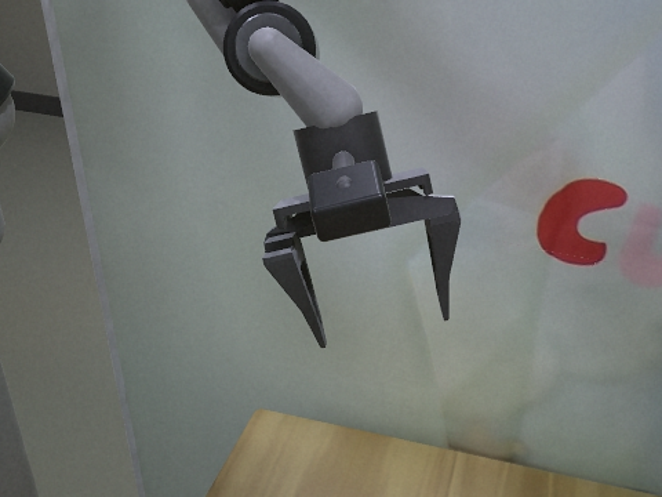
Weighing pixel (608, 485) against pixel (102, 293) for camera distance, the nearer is pixel (608, 485).
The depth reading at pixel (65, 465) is 204 cm.
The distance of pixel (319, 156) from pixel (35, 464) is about 176 cm.
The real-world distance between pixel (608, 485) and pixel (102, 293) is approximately 69 cm.
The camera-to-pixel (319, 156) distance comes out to 54 cm.
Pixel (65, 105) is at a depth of 100 cm.
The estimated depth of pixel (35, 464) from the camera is 204 cm.
